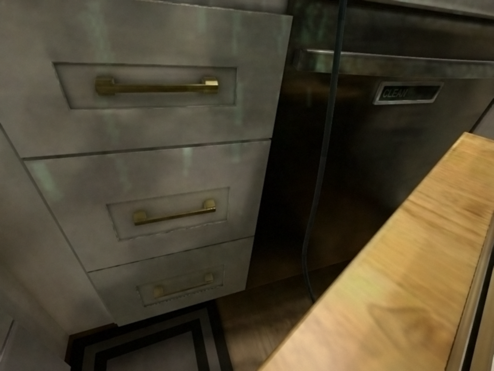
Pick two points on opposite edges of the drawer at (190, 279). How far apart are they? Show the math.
Actual span ≈ 36.6 cm
Edge pixels: (102, 299), (248, 267)
Span in pixels = sqrt((248 - 102)^2 + (299 - 267)^2) = 149 px
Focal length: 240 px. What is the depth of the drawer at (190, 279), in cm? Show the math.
Depth = focal length * actual span / span in pixels = 240 * 36.6 / 149 = 59.0 cm
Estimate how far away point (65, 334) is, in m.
0.612
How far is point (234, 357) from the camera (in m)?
0.724
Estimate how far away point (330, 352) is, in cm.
12.9
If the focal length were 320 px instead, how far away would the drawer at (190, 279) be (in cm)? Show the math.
Depth = focal length * actual span / span in pixels = 320 * 36.6 / 149 = 78.6 cm
